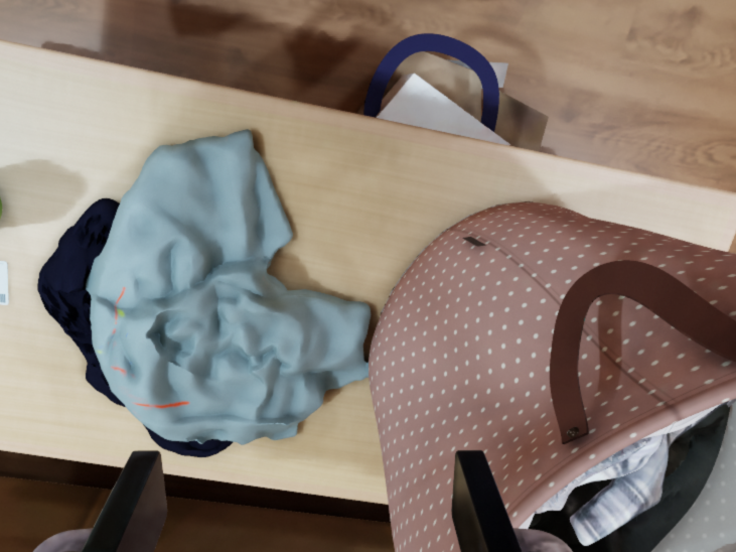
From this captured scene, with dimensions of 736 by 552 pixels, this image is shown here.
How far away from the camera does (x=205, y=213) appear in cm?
65.2

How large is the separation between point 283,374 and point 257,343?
52 millimetres

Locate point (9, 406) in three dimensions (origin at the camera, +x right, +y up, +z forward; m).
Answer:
(-0.446, -0.162, 0.731)

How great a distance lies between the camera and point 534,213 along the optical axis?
2.109 ft

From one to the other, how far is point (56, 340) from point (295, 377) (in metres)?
0.295

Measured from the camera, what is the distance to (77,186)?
665 mm

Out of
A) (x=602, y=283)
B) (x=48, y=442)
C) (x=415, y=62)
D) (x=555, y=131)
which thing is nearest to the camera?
(x=602, y=283)

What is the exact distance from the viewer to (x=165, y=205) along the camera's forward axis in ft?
2.094

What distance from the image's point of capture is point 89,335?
0.692m

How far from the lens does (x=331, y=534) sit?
1.191 meters

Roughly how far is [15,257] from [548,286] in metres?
0.581

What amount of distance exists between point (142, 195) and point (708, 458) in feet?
2.080

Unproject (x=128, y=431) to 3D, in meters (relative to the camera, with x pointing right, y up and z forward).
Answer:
(-0.306, -0.198, 0.758)

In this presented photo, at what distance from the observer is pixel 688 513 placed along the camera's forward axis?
63.4 cm

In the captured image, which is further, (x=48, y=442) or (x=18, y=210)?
(x=48, y=442)

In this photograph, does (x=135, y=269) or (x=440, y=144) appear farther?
(x=440, y=144)

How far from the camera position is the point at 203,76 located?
3.487 feet
